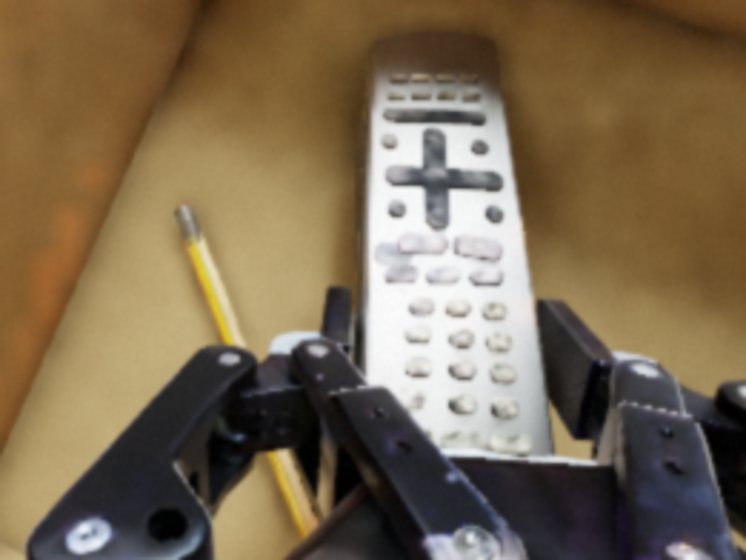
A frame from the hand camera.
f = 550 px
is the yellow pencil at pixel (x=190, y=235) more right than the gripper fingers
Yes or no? no
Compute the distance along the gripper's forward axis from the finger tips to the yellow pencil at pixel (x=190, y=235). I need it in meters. 0.061 meters
